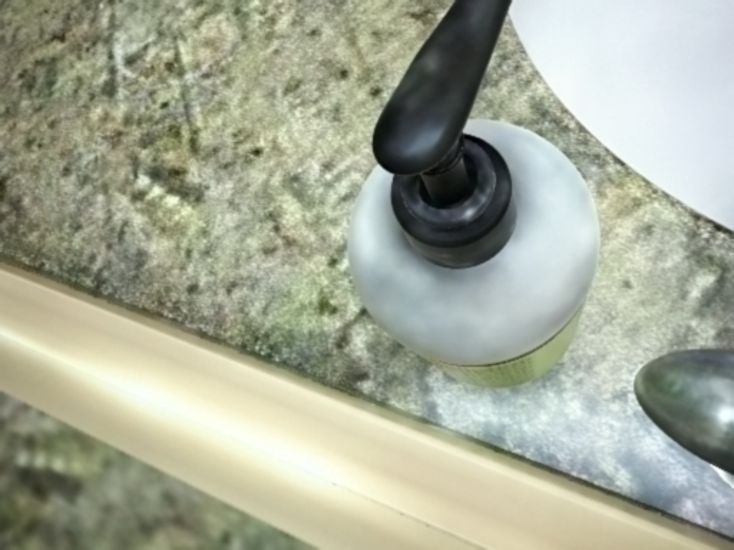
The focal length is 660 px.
At what distance from the camera does the surface at (502, 426) appear?
1) 13.7 centimetres 2) 103.8 centimetres 3) 26.9 centimetres 4) 52.8 centimetres
3
For this image, is the camera closer to the surface at (129, 454) or not, when compared with the surface at (384, 434)?
1) No 2) Yes
2
Next, the distance between the soap bottle at (486, 307) and the surface at (502, 426).
1) 6.5 centimetres 2) 12.8 centimetres
2
how far away is the surface at (384, 434) from the surface at (460, 241)
1) 2.0 centimetres 2) 4.5 centimetres 3) 0.9 centimetres
2
